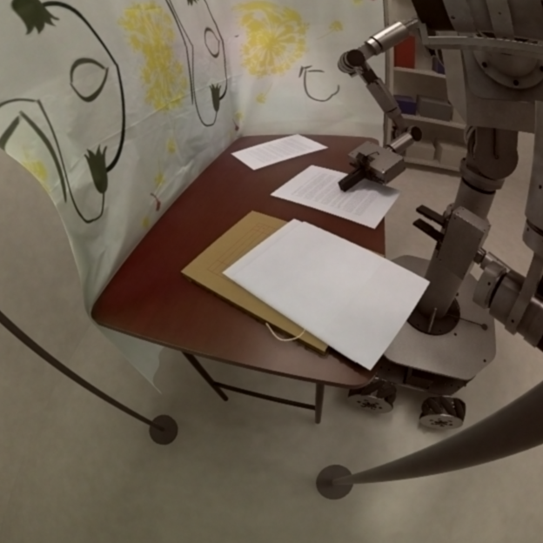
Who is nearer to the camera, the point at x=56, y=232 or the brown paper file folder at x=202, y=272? The brown paper file folder at x=202, y=272.
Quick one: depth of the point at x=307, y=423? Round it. Roughly 97 centimeters.
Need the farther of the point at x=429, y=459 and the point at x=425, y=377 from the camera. The point at x=425, y=377.
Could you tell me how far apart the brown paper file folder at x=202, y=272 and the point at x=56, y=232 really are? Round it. Roughly 124 centimeters.
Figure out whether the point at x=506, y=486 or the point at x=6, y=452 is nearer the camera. The point at x=506, y=486.
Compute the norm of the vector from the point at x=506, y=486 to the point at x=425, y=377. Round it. Roughly 68 centimeters.
